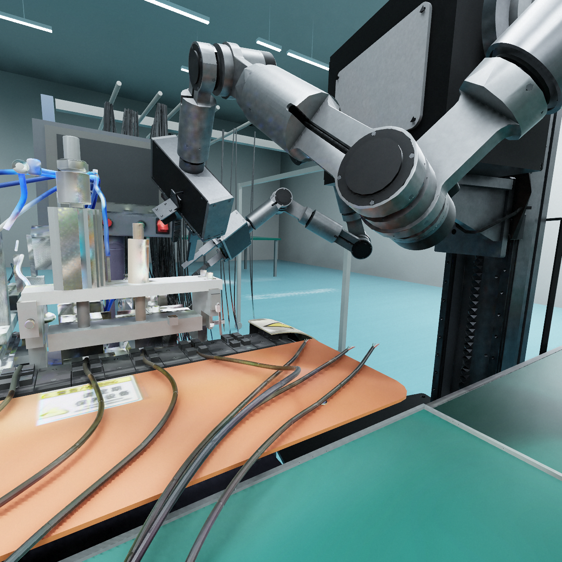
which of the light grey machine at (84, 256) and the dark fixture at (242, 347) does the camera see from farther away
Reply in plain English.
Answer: It would be the dark fixture.
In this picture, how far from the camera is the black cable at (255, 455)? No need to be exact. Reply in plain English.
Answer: That's 19 centimeters.
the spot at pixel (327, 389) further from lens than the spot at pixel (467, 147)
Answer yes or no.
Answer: yes
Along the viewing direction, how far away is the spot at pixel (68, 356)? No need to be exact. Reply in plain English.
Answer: The spot at pixel (68, 356) sits about 36 centimeters away.
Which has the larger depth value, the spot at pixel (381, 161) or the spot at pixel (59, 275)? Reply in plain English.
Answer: The spot at pixel (59, 275), I'd say.
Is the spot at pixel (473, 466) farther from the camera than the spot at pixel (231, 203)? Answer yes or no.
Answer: no
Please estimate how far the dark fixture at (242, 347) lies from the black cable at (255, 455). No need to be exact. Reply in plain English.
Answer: Looks like 19 centimeters.
